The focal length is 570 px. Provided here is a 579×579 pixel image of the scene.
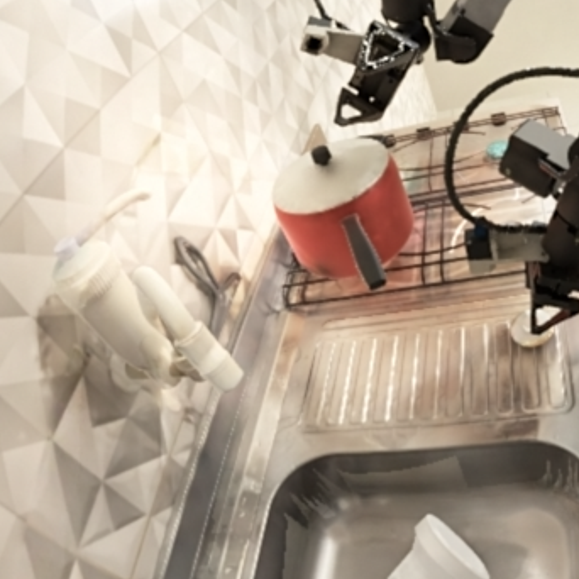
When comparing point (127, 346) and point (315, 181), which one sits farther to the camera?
point (315, 181)

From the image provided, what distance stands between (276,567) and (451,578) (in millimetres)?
219

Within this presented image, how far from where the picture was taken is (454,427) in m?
0.64

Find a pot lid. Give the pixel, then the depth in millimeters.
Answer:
(337,168), 790 millimeters

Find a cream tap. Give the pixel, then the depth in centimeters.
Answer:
(151,344), 55.7 centimeters

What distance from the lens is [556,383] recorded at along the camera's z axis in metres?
0.62

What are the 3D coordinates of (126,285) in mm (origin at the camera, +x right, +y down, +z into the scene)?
(-157, -3, 529)

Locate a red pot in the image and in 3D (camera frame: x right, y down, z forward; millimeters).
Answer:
[385, 234], at (135, -78, 791)

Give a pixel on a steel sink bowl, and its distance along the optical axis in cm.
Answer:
(535, 456), 59.6 cm

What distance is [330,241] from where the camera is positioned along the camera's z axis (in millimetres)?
784

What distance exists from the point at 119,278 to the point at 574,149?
440 mm

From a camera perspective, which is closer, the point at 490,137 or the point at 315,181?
the point at 315,181

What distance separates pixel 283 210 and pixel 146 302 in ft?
1.22

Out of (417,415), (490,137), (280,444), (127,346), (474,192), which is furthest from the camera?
(490,137)

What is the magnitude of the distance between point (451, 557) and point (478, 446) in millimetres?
134

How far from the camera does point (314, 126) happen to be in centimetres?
123.3

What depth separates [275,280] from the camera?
3.142 ft

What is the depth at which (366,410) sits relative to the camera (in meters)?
0.72

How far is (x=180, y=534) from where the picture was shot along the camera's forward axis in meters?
0.64

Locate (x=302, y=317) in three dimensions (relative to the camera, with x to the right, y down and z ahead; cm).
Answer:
(2.0, 4.4, 89.1)

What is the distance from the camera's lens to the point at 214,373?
369 mm
